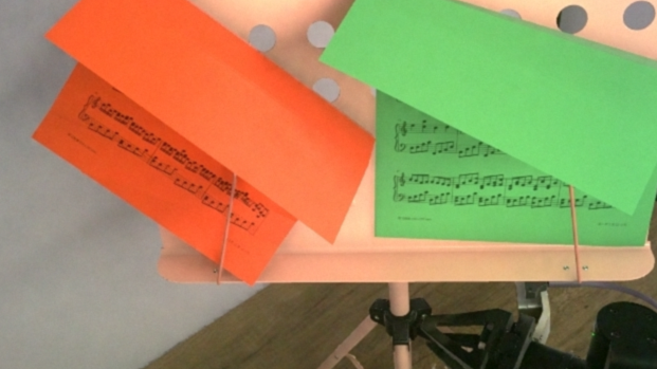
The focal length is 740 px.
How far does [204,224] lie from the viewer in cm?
59.6

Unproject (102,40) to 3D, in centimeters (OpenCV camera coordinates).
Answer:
(-13.4, -8.5, 43.7)

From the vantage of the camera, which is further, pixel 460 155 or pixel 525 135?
pixel 460 155

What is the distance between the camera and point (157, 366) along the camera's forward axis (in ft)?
3.560

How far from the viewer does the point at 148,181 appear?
1.931 ft

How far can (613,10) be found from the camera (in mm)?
505

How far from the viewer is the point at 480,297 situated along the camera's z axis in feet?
3.697

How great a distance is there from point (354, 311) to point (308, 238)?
1.746ft

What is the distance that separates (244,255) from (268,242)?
0.070ft

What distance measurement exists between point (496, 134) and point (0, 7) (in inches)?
19.80

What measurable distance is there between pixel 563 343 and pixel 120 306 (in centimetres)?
61.8

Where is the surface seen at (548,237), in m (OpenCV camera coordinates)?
(0.174, 0.042, 0.594)

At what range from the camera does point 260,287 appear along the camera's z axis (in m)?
1.185

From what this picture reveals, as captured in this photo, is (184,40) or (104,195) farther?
(104,195)

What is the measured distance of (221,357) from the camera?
1.087 meters

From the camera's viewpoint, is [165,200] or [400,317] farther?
[400,317]

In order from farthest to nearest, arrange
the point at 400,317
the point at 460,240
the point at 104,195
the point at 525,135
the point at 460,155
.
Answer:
the point at 104,195 > the point at 400,317 > the point at 460,240 > the point at 460,155 > the point at 525,135

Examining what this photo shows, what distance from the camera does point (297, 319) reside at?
3.692 ft

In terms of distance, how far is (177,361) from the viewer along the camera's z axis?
1089 millimetres

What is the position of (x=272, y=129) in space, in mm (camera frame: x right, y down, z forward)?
(-36, -35, 477)

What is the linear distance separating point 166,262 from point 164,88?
225 mm

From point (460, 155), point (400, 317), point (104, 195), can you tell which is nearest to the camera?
point (460, 155)

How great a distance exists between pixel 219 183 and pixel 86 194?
34.6 cm
